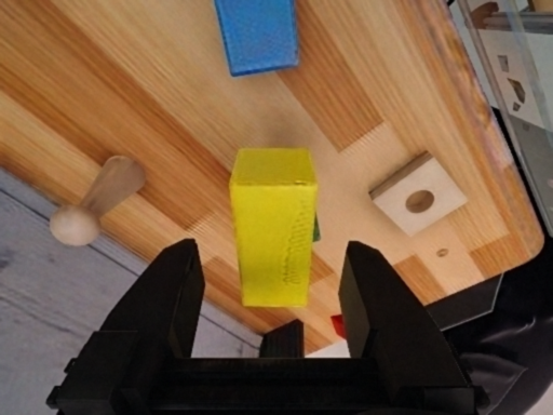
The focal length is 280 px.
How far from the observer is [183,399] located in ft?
0.21

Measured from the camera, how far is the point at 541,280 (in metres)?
0.29

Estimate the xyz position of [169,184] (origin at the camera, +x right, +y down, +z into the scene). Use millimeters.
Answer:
(-70, -15, 184)

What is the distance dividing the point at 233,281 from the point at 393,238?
13.1cm

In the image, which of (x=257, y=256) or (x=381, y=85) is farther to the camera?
(x=381, y=85)

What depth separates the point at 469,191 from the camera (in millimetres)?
186

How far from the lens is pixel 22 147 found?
17.1 cm

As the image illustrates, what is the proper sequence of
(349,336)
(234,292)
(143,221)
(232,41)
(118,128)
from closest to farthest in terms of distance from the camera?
(349,336) → (232,41) → (118,128) → (143,221) → (234,292)

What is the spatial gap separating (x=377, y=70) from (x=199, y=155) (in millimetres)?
110

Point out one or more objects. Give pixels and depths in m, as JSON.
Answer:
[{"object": "square wooden block", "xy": [435, 197], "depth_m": 0.176}, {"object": "yellow block", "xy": [288, 199], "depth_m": 0.091}]

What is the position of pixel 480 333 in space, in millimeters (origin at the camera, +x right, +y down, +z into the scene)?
(225, 139, 313)

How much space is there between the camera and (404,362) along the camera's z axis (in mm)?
62

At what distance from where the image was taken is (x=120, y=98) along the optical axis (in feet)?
0.51

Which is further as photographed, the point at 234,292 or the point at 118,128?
the point at 234,292

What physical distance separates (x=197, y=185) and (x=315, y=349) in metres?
0.22

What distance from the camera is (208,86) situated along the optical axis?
0.495ft

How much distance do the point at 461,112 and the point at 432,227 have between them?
8.2cm

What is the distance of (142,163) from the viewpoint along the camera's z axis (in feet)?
0.58
